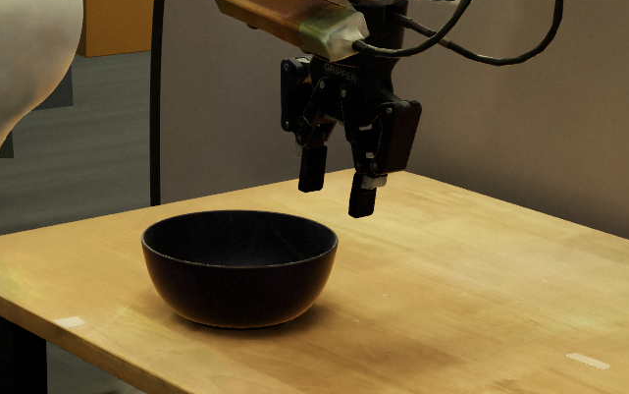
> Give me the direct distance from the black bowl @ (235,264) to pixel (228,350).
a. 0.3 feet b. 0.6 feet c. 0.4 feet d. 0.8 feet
b.
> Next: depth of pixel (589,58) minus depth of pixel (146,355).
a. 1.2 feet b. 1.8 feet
a.
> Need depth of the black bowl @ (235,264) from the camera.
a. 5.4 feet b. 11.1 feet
a.
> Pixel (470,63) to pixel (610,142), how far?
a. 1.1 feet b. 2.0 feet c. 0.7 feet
c.
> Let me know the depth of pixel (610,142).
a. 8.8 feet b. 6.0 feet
b.
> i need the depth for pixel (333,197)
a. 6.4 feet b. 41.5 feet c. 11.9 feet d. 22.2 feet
a.
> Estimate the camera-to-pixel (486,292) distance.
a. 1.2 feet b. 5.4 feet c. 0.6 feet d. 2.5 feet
b.
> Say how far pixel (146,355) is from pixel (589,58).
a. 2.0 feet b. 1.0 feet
a.
